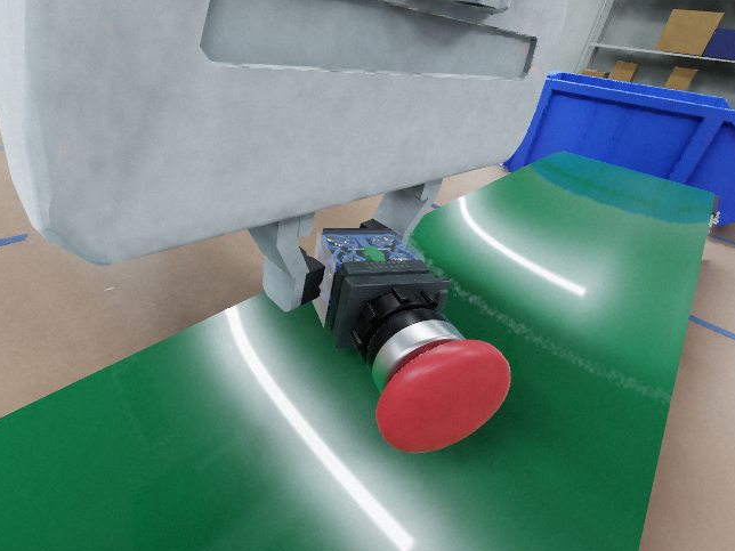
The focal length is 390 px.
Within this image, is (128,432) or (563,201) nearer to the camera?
(128,432)

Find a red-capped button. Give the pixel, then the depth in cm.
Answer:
[398, 314], 12.2 cm

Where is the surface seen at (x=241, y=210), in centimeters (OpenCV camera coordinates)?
(-3.0, -1.6, 8.5)

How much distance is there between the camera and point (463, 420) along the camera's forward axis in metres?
0.11

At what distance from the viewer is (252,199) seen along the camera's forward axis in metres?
0.09

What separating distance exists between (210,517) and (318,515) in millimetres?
30

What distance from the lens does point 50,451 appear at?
0.358 ft

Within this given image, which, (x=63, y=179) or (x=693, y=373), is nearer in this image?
(x=63, y=179)

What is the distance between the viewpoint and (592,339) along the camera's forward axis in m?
0.20

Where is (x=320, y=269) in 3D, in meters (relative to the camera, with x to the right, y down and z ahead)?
(-0.019, -0.003, 0.139)

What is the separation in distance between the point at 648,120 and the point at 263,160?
607 millimetres

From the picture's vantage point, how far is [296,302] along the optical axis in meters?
0.14

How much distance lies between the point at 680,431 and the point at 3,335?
410mm

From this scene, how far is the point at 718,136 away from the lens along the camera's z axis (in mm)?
501

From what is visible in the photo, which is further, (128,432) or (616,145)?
(616,145)

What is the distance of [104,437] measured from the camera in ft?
0.38

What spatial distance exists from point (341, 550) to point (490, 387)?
0.06 m

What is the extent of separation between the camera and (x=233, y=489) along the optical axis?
0.12m
